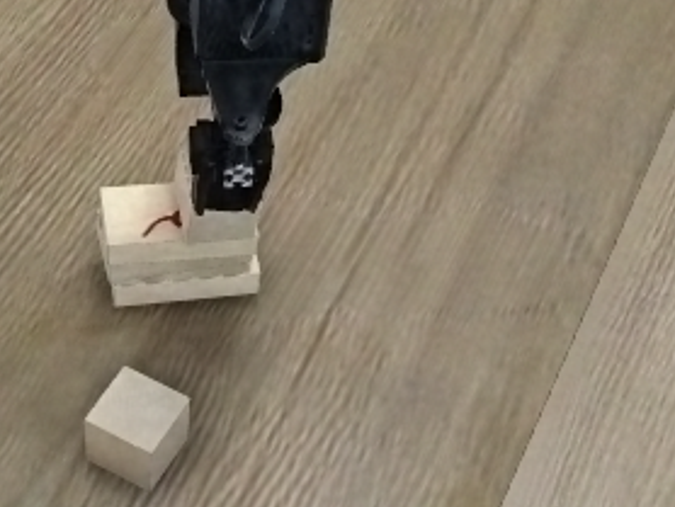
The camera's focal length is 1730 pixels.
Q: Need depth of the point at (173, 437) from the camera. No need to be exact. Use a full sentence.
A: The point at (173, 437) lies at roughly 68 centimeters from the camera.
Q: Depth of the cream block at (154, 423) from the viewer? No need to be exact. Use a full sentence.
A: Looking through the camera, the cream block at (154, 423) is about 67 centimeters away.
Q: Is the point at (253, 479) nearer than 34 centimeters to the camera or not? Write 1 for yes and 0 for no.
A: 0
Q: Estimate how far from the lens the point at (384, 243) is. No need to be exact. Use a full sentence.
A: In camera coordinates, the point at (384, 243) has a depth of 77 centimeters.
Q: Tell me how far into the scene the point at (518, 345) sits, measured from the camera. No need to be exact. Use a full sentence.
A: From the look of it, the point at (518, 345) is 74 centimeters from the camera.
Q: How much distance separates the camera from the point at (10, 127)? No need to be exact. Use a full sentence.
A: In this image, the depth of the point at (10, 127) is roughly 79 centimeters.
